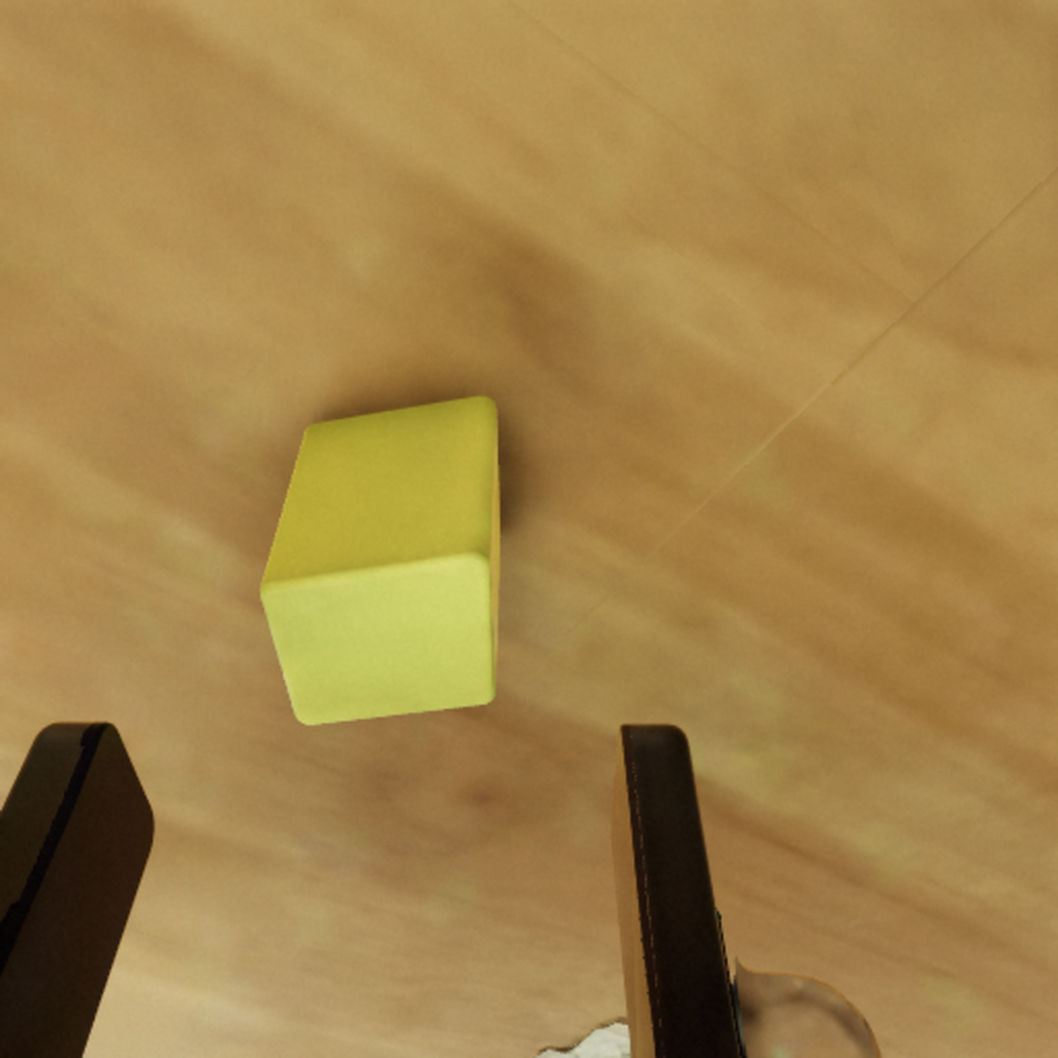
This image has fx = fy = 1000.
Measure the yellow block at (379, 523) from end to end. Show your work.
True span: about 4.3 cm
Edges: (376, 413), (385, 716)
Span in the image = sqrt((385 - 376)^2 + (716 - 413)^2) = 303 px
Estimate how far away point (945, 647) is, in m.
0.180
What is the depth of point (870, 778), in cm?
20.6
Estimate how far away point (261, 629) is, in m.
0.177
